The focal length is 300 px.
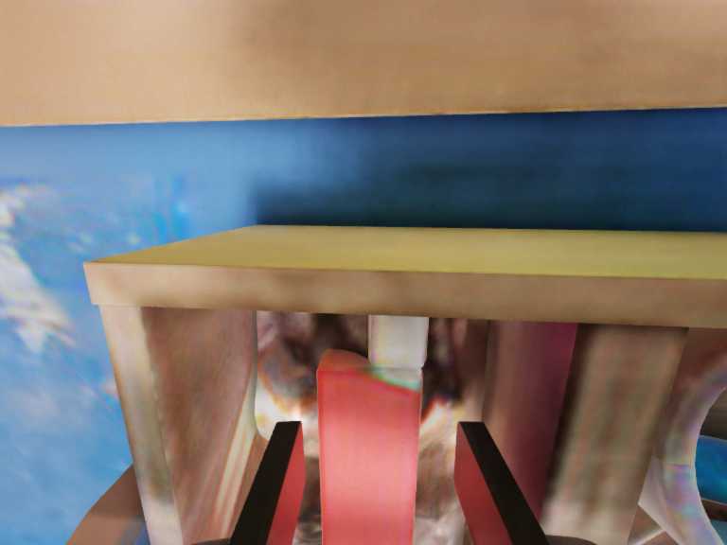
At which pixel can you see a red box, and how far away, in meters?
(380, 385), 0.095 meters

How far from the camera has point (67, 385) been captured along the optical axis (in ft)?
0.552

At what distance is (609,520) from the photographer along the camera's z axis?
77 millimetres

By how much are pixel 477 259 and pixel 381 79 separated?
8.0cm

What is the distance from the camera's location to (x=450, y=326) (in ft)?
0.366

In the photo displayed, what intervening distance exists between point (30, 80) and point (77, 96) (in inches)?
0.74

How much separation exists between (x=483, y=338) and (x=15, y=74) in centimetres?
20.4

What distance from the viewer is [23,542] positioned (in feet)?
0.667

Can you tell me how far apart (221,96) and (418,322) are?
0.353 feet

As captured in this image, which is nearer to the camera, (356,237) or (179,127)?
(356,237)

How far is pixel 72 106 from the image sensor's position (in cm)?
11.7

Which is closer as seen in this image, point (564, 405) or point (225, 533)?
point (564, 405)

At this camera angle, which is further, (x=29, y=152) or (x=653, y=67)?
(x=29, y=152)

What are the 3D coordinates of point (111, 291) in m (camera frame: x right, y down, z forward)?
(-0.050, 0.004, 0.060)

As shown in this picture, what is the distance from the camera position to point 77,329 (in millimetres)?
159

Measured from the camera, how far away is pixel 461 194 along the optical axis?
127 mm

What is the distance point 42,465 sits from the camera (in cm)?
18.5

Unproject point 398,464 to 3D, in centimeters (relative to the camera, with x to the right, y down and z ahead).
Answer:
(1.2, 6.5, 10.2)
